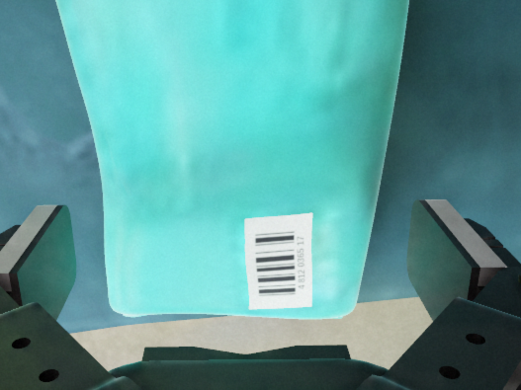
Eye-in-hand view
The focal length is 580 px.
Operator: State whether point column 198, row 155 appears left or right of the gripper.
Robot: left
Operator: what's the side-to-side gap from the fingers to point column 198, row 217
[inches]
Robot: left 0.5 inches
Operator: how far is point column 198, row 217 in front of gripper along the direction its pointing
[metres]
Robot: 0.017 metres
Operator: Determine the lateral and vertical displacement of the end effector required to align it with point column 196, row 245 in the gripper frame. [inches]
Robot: left 0.5 inches, down 0.6 inches
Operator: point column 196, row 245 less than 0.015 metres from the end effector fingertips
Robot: no
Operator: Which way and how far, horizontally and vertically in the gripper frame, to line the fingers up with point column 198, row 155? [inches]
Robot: left 0.4 inches, up 0.7 inches
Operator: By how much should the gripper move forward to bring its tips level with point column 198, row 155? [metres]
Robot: 0.010 metres
